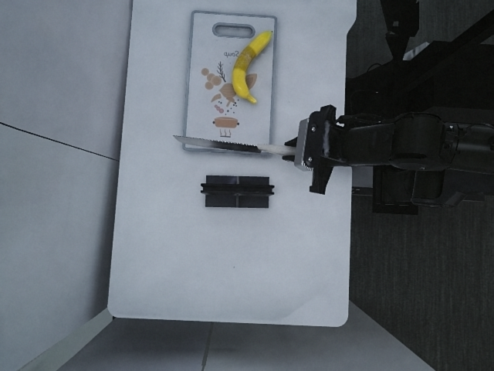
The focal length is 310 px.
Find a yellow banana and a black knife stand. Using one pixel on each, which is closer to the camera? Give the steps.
Yellow banana: pixel (241, 74), depth: about 74.5 cm
Black knife stand: pixel (243, 185), depth: about 64.6 cm
Depths: 64.6 < 74.5
Answer: black knife stand
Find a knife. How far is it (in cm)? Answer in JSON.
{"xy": [289, 151], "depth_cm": 55.1}
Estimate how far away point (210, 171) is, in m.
0.77
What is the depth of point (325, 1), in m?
0.81
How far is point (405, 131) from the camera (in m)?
0.38
